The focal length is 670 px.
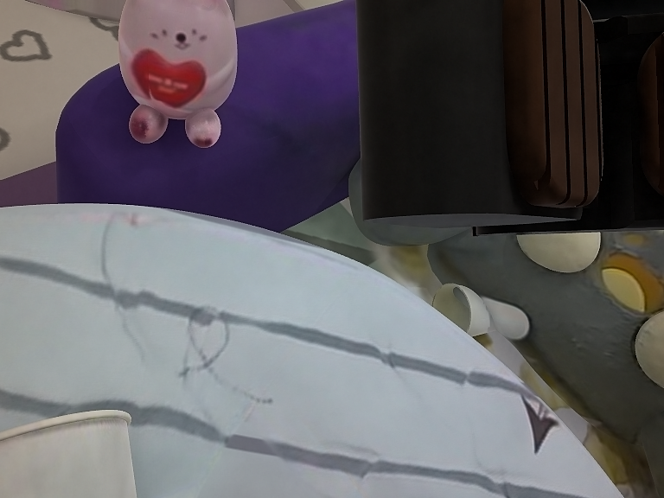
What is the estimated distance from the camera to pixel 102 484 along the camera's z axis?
232 millimetres

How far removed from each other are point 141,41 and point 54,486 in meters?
0.413

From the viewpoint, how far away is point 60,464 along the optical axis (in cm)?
22.5

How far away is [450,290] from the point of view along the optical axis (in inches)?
34.65

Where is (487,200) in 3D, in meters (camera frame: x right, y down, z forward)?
(0.011, -0.003, 0.047)

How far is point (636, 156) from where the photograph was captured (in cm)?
6.5

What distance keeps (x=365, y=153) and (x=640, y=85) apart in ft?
0.103

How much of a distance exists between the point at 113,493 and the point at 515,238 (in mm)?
656

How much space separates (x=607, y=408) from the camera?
0.803 metres

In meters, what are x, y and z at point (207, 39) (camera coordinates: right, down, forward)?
(-0.102, -0.172, 0.548)

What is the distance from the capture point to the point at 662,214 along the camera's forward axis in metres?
0.064

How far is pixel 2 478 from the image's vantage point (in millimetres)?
217

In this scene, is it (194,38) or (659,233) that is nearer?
(194,38)

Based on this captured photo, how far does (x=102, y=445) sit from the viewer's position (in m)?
0.238

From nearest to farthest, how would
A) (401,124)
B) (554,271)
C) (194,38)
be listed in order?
(401,124) < (194,38) < (554,271)

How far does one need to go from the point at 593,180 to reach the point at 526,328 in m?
0.798

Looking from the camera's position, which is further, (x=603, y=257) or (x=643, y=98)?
(x=603, y=257)

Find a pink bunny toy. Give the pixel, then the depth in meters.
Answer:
[170, 70], 0.555 meters
